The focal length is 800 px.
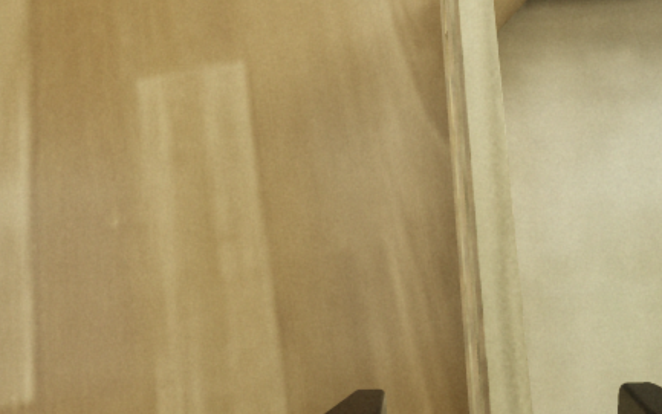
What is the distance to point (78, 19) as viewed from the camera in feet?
0.70

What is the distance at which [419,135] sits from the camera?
0.19 meters

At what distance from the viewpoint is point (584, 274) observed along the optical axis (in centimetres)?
17.0

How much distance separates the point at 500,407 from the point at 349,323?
71 millimetres

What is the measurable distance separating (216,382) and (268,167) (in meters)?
0.05

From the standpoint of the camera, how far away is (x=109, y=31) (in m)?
0.21

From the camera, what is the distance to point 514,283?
0.11 m

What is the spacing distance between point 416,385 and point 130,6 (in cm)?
12.3

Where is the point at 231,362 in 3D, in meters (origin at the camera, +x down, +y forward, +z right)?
(0.034, 0.176, -0.022)

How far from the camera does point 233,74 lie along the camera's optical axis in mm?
203

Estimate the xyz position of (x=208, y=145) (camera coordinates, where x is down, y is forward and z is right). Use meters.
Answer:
(-0.015, 0.197, -0.029)

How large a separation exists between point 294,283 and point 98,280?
45 millimetres

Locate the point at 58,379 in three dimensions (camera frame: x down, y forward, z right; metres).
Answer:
(0.038, 0.179, -0.060)

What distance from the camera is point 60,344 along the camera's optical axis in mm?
182

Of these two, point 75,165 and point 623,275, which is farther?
point 75,165

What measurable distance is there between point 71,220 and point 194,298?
1.44 inches

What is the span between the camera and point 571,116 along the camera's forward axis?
0.18 meters

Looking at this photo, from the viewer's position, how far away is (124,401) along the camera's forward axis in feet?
0.58

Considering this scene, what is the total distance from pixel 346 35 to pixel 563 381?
0.10 metres
